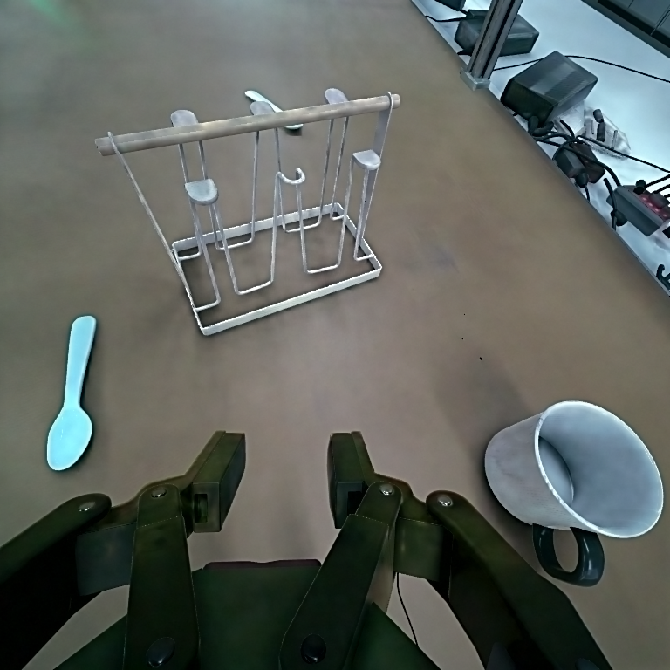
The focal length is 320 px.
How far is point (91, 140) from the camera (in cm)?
48.8
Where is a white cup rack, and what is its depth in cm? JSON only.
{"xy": [183, 121], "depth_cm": 26.9}
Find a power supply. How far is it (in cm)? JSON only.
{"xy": [521, 94], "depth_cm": 66.4}
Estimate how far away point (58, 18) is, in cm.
66.7
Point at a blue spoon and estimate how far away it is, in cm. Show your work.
Position in the image: (68, 428)
Edges: (62, 470), (95, 317)
Size in the image = √((95 - 62)² + (470 - 317)²) = 157 px
Real size ≈ 15.3 cm
Depth = focal length × real size / size in the image = 320 × 15.3 / 157 = 31.2 cm
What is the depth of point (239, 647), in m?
0.061
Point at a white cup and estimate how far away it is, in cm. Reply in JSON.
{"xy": [559, 464], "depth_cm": 31.0}
